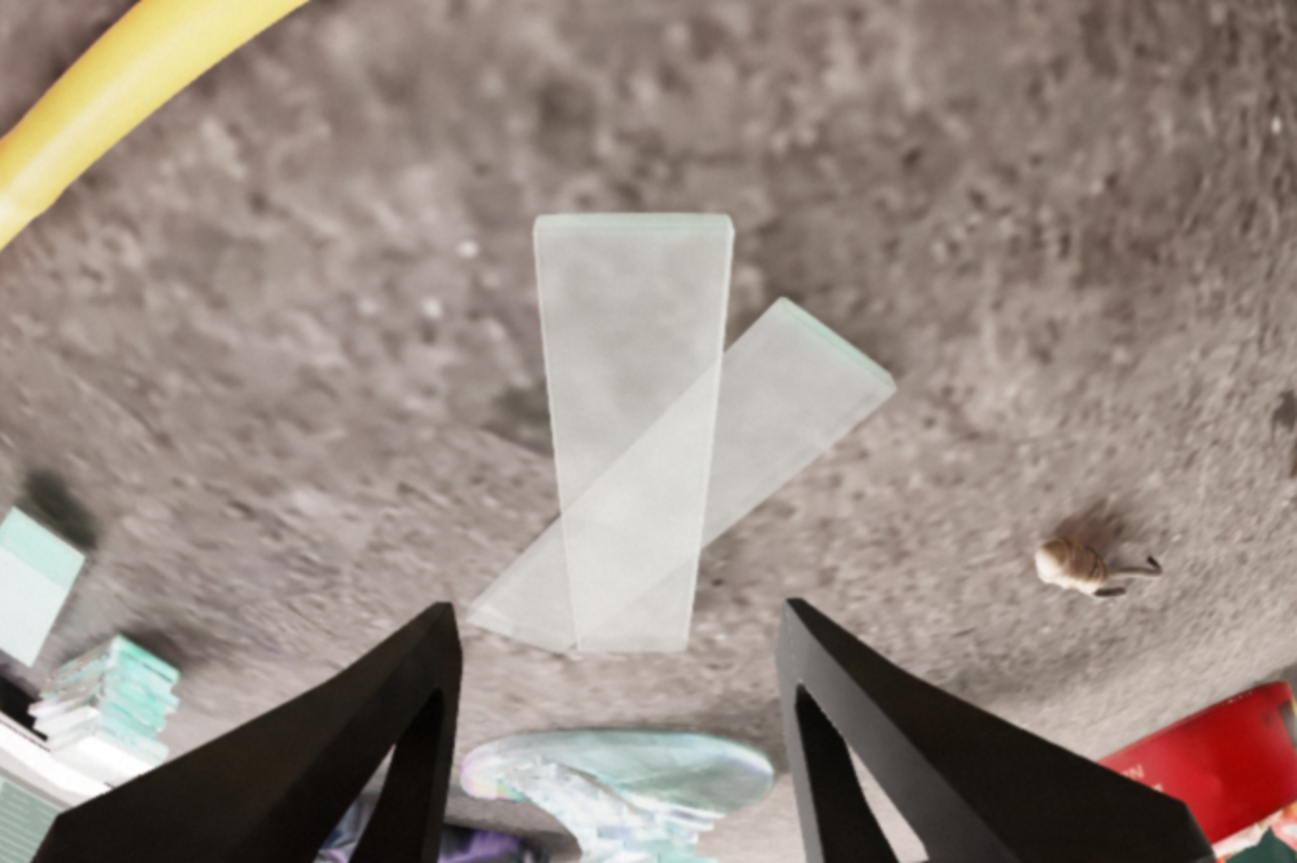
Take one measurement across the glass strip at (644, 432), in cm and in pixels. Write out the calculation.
Actual size ≈ 2.8 cm
Edge pixels: (552, 432), (713, 432)
Apparent size = 713 − 552 = 161 px
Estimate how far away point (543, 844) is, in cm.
37.7
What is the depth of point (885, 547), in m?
0.161
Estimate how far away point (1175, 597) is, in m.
0.192
